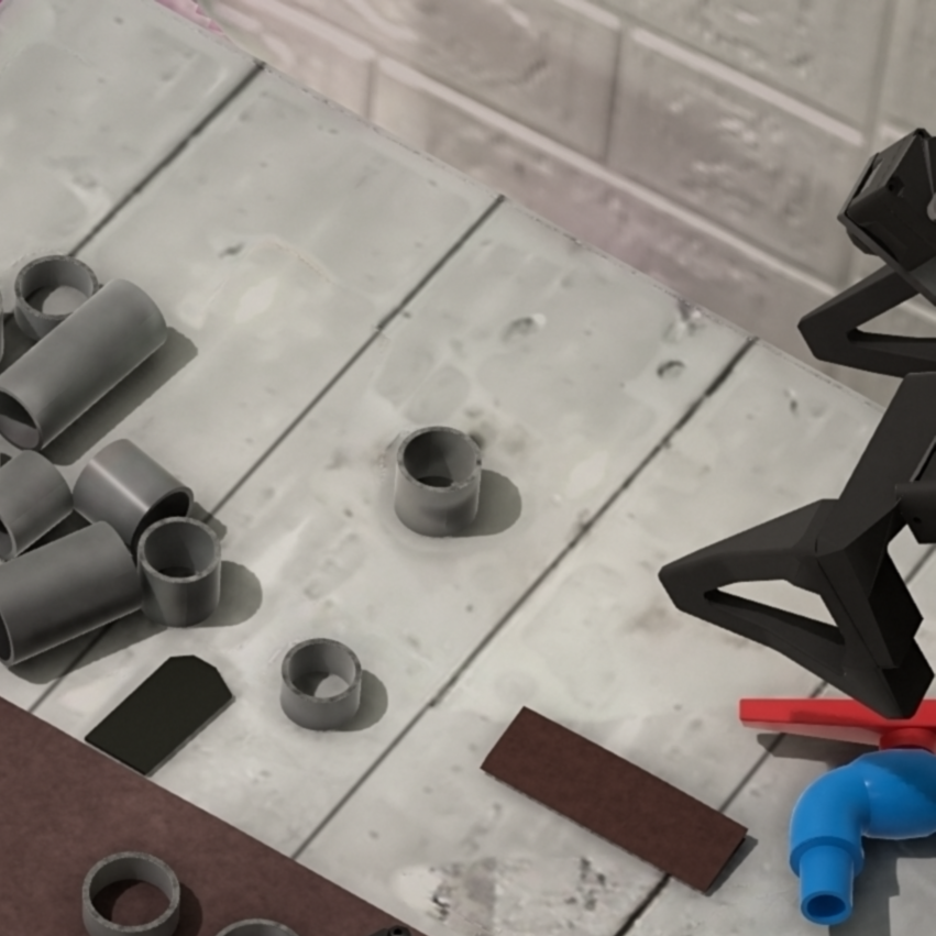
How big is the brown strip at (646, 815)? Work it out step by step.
True span ≈ 7.7 cm
Edge pixels: (501, 735), (729, 861)
Span in pixels = √((729 - 501)² + (861 - 735)²) = 260 px
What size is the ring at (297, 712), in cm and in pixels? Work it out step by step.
True span ≈ 2.7 cm
Edge pixels: (316, 730), (324, 638)
Span in pixels = √((324 - 316)² + (730 - 638)²) = 92 px
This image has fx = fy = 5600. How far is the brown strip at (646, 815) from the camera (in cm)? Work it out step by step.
Distance = focal length × true span / span in pixels = 5600 × 7.7 / 260 = 165.8 cm
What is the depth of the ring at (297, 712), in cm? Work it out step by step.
Distance = focal length × true span / span in pixels = 5600 × 2.7 / 92 = 164.3 cm
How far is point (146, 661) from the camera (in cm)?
164.3
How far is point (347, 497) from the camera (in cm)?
168.3
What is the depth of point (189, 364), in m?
1.713
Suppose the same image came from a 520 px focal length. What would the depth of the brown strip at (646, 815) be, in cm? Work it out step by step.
Distance = focal length × true span / span in pixels = 520 × 7.7 / 260 = 15.4 cm
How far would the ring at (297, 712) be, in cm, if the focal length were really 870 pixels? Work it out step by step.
Distance = focal length × true span / span in pixels = 870 × 2.7 / 92 = 25.5 cm
